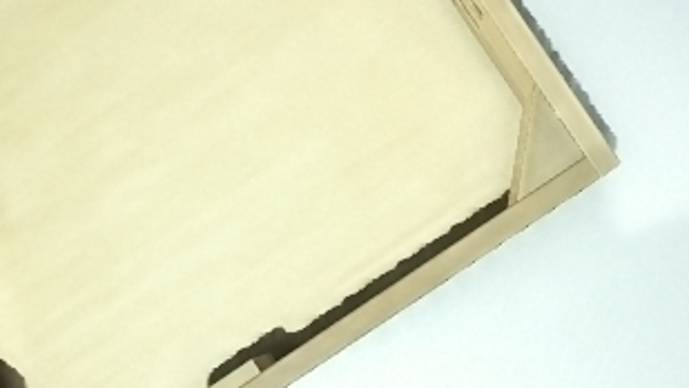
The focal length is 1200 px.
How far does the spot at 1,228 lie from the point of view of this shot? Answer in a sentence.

It's about 0.451 meters away.

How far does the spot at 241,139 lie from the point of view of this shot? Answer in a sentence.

It's about 0.448 meters away.

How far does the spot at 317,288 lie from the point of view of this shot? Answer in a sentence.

It's about 0.441 meters away.

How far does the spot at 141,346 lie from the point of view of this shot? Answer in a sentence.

It's about 0.443 meters away.

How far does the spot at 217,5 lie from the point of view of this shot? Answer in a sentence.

It's about 0.453 meters away.

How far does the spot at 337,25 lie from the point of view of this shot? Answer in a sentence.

It's about 0.450 meters away.

